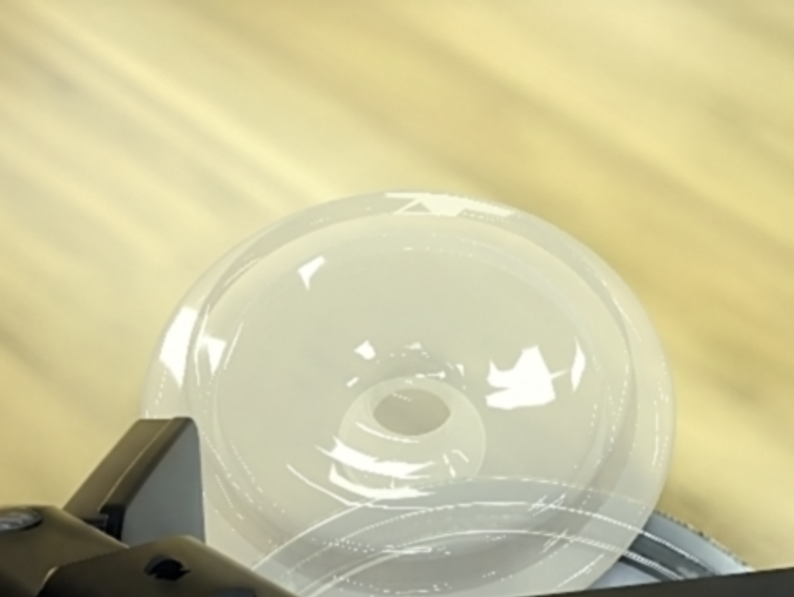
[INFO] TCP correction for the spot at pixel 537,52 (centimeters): left: 0 / up: 5
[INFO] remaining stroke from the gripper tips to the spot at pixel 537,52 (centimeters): 15
